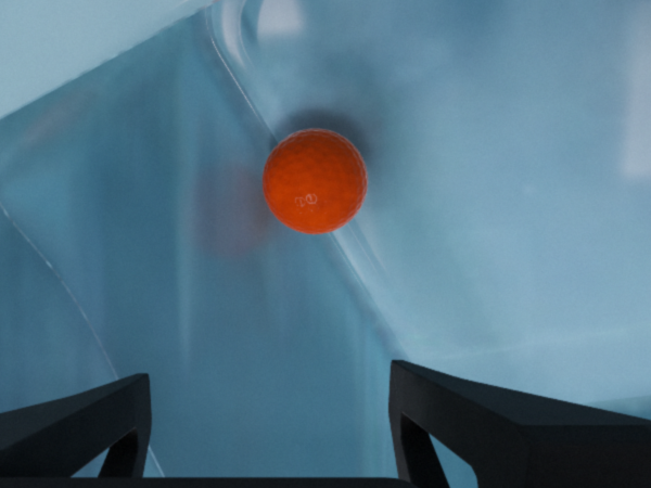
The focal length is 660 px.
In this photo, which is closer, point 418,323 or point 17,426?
point 17,426

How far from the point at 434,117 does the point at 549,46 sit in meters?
0.049

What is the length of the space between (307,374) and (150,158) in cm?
11.4

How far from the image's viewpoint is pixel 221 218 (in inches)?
9.97

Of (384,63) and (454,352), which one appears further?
(454,352)

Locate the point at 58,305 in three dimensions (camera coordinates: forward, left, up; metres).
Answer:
(0.181, 0.075, -0.017)

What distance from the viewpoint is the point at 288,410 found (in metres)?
0.263

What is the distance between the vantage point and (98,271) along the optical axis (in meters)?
0.195

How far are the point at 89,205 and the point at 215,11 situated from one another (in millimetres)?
104

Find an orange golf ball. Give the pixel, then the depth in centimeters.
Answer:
(329,166), 25.2 centimeters

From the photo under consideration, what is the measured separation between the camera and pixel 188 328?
0.224 meters

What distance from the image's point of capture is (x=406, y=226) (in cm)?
30.4

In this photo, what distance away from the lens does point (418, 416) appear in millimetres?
129

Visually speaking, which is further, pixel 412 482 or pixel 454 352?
pixel 454 352

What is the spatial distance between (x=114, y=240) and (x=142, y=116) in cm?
4.9

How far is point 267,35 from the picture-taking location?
25.9cm

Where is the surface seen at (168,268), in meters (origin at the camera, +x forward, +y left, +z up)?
(0.222, 0.053, -0.008)

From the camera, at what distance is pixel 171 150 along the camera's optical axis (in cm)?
23.6
